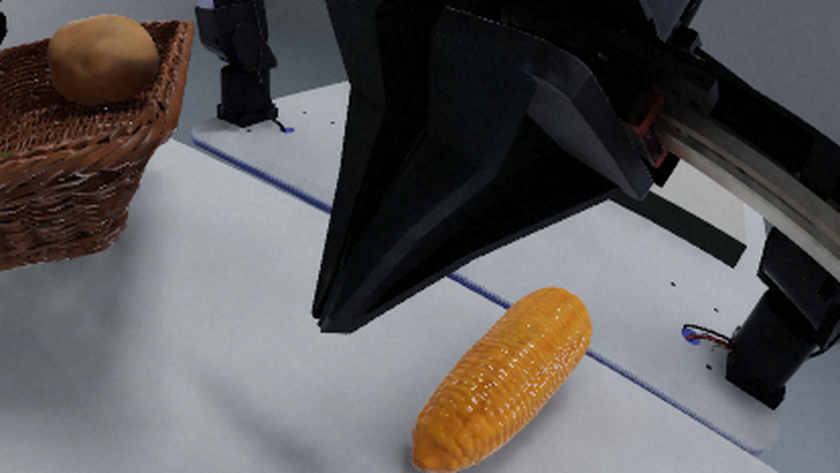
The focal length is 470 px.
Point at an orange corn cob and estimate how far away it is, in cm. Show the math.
Pixel: (504, 362)
Edges: (466, 353), (533, 417)
Apparent size = √((533 - 466)² + (417 - 353)²) = 93 px
Real size ≈ 4.3 cm
Depth = focal length · real size / apparent size = 470 · 4.3 / 93 = 21.7 cm
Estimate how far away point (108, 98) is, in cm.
26.7
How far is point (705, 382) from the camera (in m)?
0.293
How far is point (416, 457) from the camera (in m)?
0.186
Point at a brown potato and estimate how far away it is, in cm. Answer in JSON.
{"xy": [116, 41], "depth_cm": 24.6}
